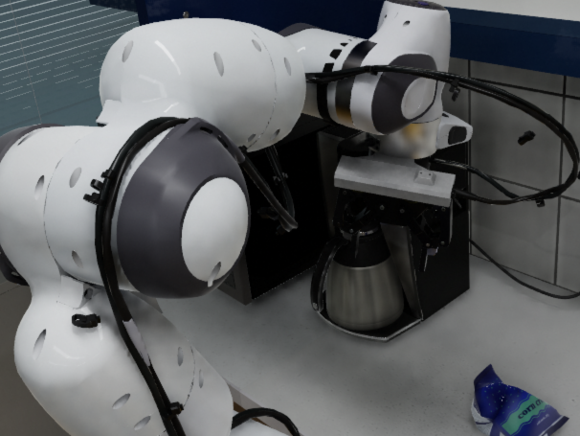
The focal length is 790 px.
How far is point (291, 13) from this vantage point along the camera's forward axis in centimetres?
102.2

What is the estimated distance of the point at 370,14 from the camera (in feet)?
3.710

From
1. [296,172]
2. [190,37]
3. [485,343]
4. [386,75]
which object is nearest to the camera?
[190,37]

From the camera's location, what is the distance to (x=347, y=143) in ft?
4.721

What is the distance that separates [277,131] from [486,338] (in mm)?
960

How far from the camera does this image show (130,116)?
1.794 feet

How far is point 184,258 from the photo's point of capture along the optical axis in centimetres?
48.3

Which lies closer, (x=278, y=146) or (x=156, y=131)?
(x=156, y=131)

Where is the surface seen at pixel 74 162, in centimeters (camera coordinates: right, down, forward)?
(-14.1, -3.6, 51.1)

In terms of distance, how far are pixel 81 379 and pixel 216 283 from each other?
0.360 feet

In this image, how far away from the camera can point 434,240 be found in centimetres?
100.7

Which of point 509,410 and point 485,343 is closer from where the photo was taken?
point 509,410

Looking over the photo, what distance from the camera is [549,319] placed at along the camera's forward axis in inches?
59.56

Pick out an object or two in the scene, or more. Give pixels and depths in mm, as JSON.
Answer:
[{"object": "steel coffee carafe", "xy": [364, 278], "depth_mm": 1476}, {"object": "blue chip bag", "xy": [500, 413], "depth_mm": 1251}]

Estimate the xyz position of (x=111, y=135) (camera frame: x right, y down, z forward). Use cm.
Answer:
(-11.9, -5.5, 52.4)

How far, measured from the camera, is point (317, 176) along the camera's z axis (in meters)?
1.637

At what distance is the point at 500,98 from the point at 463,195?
153 mm

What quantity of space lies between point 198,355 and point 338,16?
61.7 cm
